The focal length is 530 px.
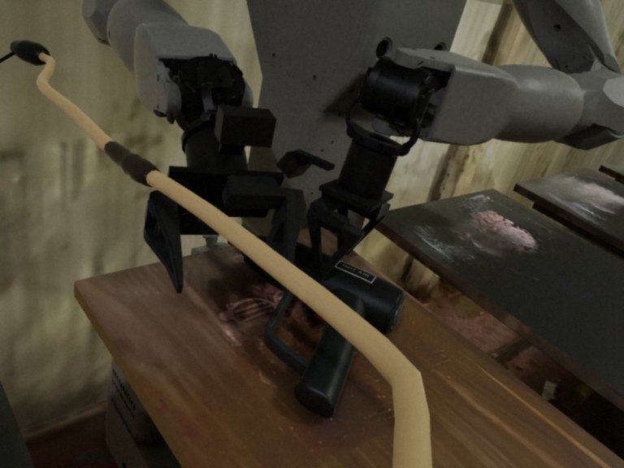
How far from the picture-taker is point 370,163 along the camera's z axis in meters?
0.591

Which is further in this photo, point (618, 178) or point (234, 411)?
point (618, 178)

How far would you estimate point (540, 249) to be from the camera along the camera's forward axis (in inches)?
38.66

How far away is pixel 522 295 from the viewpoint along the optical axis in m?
0.822

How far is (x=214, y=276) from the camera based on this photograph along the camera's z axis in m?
0.697

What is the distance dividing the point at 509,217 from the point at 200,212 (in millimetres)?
972

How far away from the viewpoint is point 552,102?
682 millimetres

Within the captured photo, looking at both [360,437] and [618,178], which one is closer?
[360,437]

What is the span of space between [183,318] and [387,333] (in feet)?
0.802

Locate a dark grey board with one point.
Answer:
(587, 210)

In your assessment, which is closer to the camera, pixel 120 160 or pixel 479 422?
pixel 120 160

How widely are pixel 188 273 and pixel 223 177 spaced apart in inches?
10.41

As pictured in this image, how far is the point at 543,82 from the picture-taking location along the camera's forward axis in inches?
26.59

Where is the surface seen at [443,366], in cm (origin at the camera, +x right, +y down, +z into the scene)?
(16.1, 16.2, 64.5)

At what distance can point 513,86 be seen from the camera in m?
0.627

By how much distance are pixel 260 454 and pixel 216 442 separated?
0.137 ft

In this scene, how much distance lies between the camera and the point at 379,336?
0.489 ft

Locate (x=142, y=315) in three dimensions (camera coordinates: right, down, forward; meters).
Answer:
(-0.194, 0.094, 0.603)

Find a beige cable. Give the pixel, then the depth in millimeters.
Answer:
(417, 444), 109 millimeters
